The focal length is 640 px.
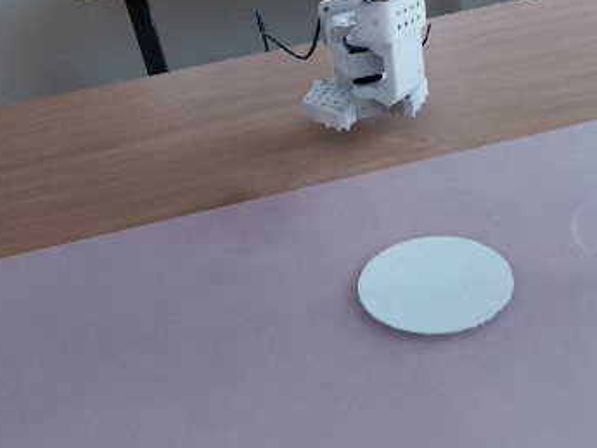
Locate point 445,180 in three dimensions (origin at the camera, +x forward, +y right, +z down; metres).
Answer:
(0.464, 0.110, -0.032)

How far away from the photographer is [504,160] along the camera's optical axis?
474 mm

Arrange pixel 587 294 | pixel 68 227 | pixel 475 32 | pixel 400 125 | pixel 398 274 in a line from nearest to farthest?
pixel 587 294, pixel 398 274, pixel 68 227, pixel 400 125, pixel 475 32

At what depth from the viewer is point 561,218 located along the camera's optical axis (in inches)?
15.63

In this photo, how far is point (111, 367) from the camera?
36.0 cm

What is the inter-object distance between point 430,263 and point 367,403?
4.27 inches

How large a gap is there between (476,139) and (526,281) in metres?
0.193

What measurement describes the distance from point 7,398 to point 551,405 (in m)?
0.279

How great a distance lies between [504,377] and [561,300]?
0.066 metres

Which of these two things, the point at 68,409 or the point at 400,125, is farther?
the point at 400,125

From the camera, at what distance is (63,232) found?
50.7 cm

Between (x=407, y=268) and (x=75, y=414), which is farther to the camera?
(x=407, y=268)

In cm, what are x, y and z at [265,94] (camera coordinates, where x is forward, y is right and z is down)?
(69.2, -3.3, -14.1)

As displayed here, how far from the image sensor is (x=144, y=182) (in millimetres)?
558

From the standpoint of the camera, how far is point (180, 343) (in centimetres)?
36.6

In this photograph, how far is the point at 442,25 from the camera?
0.799m

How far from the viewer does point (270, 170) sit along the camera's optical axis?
53.4cm
